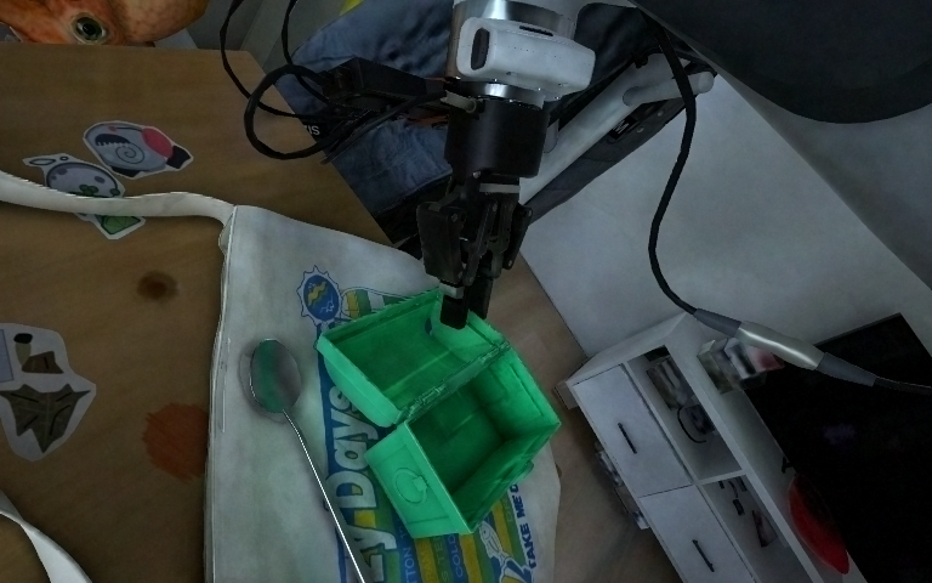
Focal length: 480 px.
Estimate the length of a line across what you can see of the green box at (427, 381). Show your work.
Real span ≈ 16.1 cm
Opposite edges: (384, 306), (498, 501)
Span in pixels = √((498 − 384)² + (501 − 306)²) = 226 px
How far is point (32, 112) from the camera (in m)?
0.29
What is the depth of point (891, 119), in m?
0.12
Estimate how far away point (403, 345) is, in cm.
39.2
